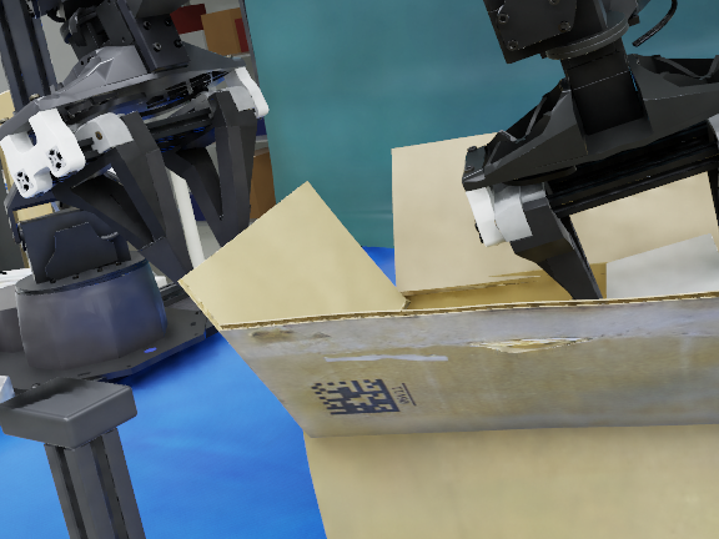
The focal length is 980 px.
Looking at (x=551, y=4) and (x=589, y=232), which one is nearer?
(x=551, y=4)

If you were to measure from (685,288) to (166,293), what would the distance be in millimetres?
784

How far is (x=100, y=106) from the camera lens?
0.497 metres

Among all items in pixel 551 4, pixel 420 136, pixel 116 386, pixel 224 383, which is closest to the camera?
pixel 116 386

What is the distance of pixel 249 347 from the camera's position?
368 mm

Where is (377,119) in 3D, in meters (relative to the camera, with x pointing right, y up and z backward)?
(0.021, 0.175, -1.148)

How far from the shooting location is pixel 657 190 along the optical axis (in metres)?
0.596

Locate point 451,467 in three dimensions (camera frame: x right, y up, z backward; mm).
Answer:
(40, -86, -423)

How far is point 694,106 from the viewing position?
41.9 cm

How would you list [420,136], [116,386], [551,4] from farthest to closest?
[420,136] → [551,4] → [116,386]

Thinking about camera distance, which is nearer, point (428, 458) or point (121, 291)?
point (428, 458)

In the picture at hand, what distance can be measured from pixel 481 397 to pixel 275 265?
0.161m

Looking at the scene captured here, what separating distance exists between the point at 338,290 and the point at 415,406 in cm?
16.6

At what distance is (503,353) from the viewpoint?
1.166ft

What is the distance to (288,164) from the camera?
1255 millimetres

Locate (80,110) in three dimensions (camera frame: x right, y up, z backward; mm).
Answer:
(-141, 80, -504)

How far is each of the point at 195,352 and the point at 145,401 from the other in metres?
0.111

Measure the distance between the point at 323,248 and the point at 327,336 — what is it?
8.76 inches

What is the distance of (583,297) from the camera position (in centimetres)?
48.8

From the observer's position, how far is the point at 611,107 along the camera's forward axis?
44.3 centimetres

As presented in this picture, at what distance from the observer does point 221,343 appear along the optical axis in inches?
37.97

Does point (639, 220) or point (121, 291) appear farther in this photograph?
point (121, 291)

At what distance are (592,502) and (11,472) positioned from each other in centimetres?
49.7
